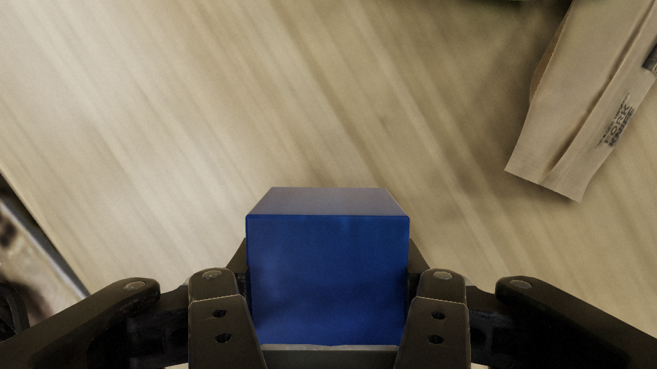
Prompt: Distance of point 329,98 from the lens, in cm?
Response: 18.6

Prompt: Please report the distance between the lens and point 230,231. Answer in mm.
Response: 200

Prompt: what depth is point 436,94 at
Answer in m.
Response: 0.184

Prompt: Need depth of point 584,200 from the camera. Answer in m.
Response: 0.192

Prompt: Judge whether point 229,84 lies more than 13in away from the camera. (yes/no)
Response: no

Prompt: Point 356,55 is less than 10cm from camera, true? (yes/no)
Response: no

